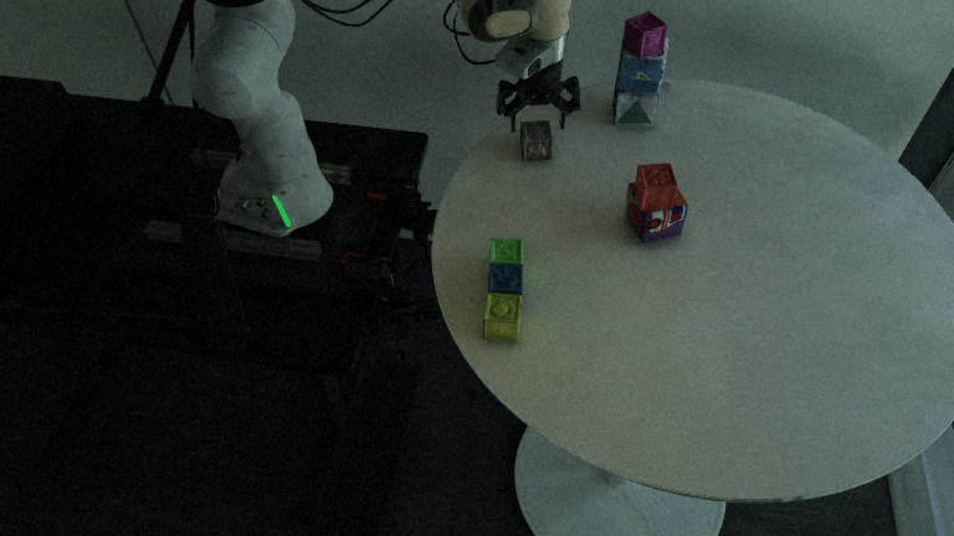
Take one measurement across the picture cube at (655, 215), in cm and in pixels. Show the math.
Physical span ≈ 10.5 cm
Edge pixels: (624, 211), (685, 219)
Span in the image = √((685 − 624)² + (219 − 211)²) = 62 px
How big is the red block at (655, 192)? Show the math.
Physical span ≈ 7.5 cm
Edge pixels: (654, 163), (657, 209)
Span in the image = √((657 − 654)² + (209 − 163)²) = 46 px
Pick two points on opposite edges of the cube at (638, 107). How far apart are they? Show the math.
Physical span ≈ 8.4 cm
Edge pixels: (612, 103), (655, 111)
Span in the image = √((655 − 612)² + (111 − 103)²) = 44 px
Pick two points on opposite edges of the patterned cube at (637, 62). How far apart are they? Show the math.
Physical span ≈ 8.2 cm
Edge pixels: (620, 60), (664, 67)
Span in the image = √((664 − 620)² + (67 − 60)²) = 45 px
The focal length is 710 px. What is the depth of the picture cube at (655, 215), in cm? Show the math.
Distance from the camera = focal length × physical span / span in the image = 710 × 10.5 / 62 = 120.2 cm
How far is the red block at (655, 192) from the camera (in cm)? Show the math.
Distance from the camera = focal length × physical span / span in the image = 710 × 7.5 / 46 = 115.8 cm
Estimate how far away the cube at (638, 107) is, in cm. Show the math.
Distance from the camera = focal length × physical span / span in the image = 710 × 8.4 / 44 = 135.5 cm
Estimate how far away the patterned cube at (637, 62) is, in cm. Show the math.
Distance from the camera = focal length × physical span / span in the image = 710 × 8.2 / 45 = 129.4 cm
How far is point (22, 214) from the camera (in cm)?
140.8
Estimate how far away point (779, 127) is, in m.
1.417
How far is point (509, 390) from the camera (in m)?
1.068
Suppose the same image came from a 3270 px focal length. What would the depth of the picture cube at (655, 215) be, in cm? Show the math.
Distance from the camera = focal length × physical span / span in the image = 3270 × 10.5 / 62 = 553.8 cm
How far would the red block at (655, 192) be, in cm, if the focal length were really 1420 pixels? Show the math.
Distance from the camera = focal length × physical span / span in the image = 1420 × 7.5 / 46 = 231.5 cm
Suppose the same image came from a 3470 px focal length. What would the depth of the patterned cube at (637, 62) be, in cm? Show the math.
Distance from the camera = focal length × physical span / span in the image = 3470 × 8.2 / 45 = 632.3 cm
